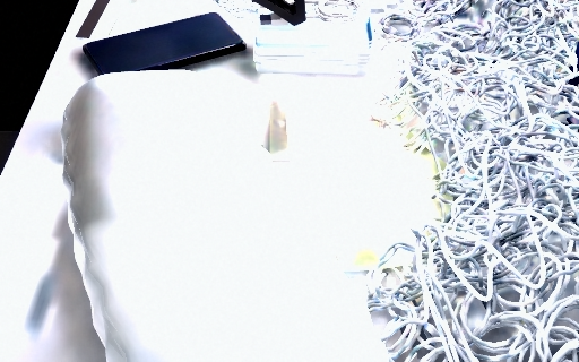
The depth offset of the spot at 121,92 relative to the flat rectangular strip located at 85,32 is -18.4 cm.
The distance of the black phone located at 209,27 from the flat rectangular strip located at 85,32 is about 14.2 cm.
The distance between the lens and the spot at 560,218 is 63.3 cm.
